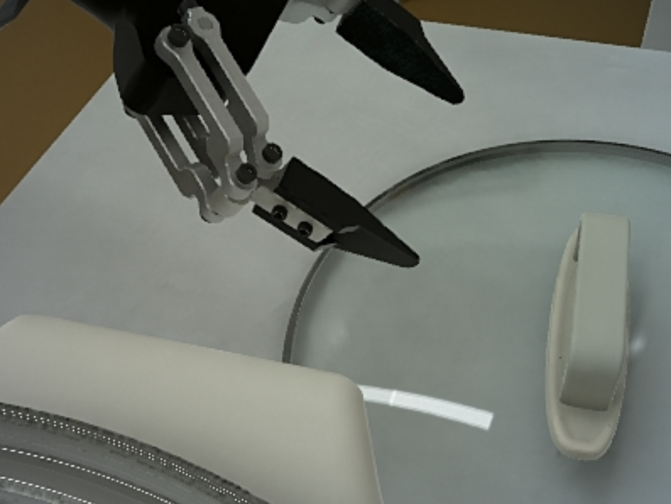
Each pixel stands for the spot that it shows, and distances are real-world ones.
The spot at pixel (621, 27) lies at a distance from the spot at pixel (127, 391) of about 70 in.
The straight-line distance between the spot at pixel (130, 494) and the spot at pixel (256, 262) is 12 in.
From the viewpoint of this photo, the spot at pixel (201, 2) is 10 in away.
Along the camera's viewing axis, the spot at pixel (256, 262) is 17 in out.
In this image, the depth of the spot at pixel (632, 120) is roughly 18 in.
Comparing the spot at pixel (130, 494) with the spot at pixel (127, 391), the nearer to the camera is the spot at pixel (130, 494).
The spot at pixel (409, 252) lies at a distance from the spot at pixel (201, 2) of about 4 in.
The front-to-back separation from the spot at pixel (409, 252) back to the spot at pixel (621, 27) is 56 in.
